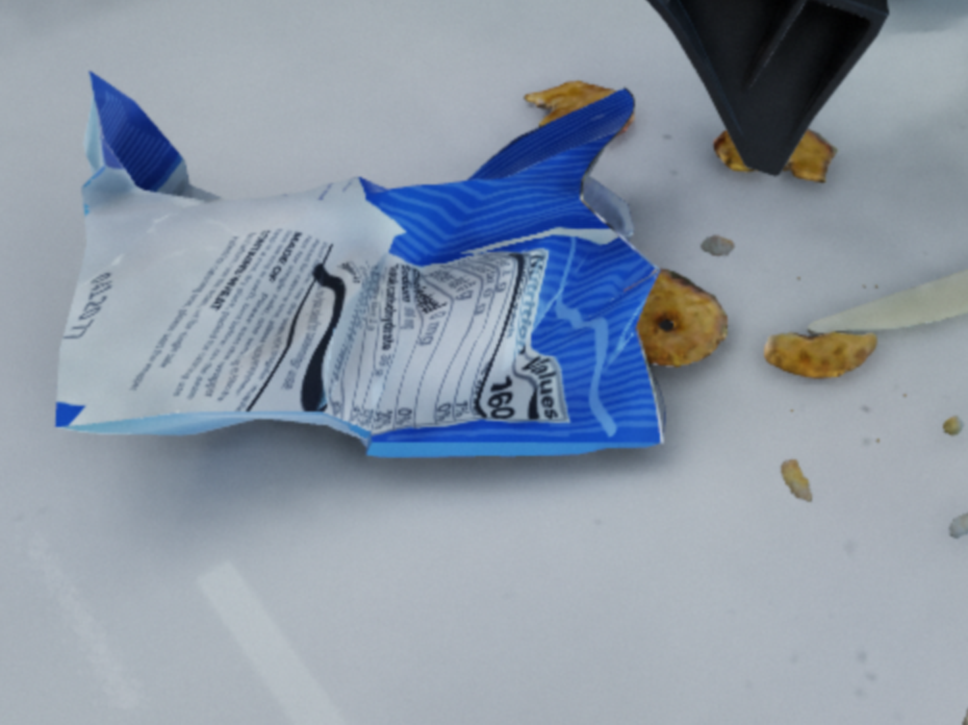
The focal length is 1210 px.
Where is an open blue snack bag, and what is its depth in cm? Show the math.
Position in the image: (399, 289)
Endpoints: (82, 260), (658, 276)
Apparent size = sqrt((658 - 82)^2 + (276 - 260)^2) = 576 px
Actual size: about 15.3 cm
Distance = focal length * actual size / apparent size = 1210 * 15.3 / 576 = 32.1 cm
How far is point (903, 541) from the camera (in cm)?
31.5
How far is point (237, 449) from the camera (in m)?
0.343
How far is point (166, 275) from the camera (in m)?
0.319
